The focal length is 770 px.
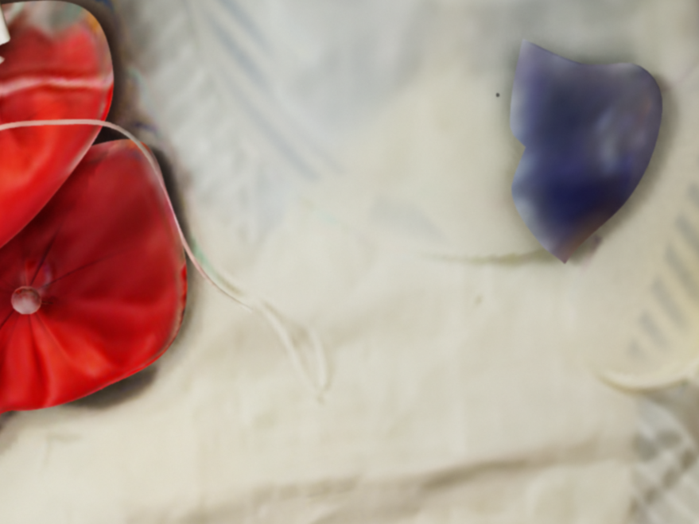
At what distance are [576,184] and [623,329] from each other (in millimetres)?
38

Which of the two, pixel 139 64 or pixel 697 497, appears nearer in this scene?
pixel 139 64

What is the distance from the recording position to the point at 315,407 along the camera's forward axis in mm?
186

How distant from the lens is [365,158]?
17.8 centimetres

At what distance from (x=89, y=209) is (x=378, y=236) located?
6.6cm

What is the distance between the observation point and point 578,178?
176 millimetres

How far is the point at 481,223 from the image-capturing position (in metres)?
0.182

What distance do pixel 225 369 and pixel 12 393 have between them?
0.158 ft

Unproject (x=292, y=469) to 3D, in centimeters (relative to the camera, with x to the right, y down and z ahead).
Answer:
(-1.4, 5.1, 18.8)

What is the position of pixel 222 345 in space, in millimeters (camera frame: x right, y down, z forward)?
(-30, 20, 182)

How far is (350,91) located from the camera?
0.176 meters

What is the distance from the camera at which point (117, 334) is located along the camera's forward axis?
17.2cm

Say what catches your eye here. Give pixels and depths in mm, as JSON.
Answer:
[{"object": "dark blue scrap", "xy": [589, 136], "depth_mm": 174}]

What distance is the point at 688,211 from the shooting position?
18.4cm

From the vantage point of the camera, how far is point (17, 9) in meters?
0.161

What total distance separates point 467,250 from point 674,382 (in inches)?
2.36

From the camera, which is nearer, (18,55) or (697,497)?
(18,55)
